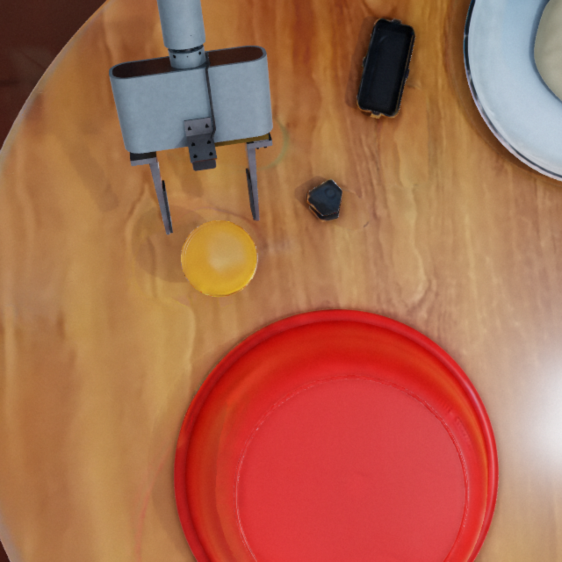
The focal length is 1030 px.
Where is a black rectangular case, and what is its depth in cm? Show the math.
Pixel: (393, 72)
Endpoints: (373, 117), (397, 19)
Size in the image = sqrt((397 - 373)**2 + (117 - 19)**2) = 101 px
Real size ~ 12.3 cm
Distance = focal length * real size / size in the image = 1030 * 12.3 / 101 = 125.4 cm
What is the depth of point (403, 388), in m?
1.128
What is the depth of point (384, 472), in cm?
112.9
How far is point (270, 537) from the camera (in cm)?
111.7
